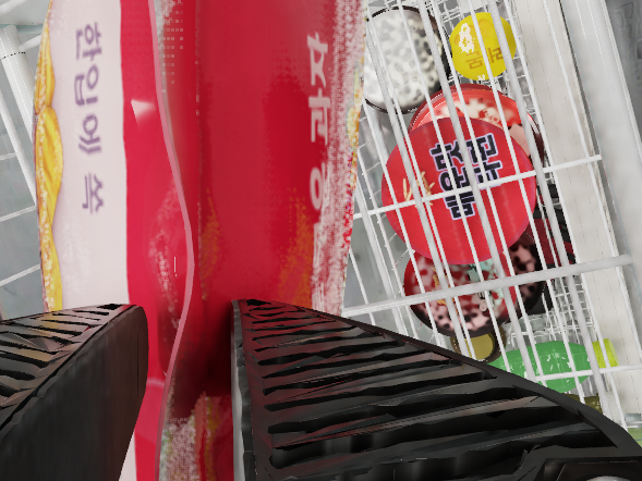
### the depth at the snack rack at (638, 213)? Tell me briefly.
The depth at the snack rack at (638, 213) is 10.9 in.

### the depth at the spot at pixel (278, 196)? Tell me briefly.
The depth at the spot at pixel (278, 196) is 3.9 in.

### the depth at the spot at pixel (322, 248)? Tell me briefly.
The depth at the spot at pixel (322, 248) is 4.5 in.

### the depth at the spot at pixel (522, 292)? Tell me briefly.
The depth at the spot at pixel (522, 292) is 30.8 in.

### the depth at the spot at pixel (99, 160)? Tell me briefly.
The depth at the spot at pixel (99, 160) is 4.0 in.

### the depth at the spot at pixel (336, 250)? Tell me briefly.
The depth at the spot at pixel (336, 250) is 4.8 in.

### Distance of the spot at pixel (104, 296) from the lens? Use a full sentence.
The distance between the lens and the spot at pixel (104, 296) is 4.1 in.

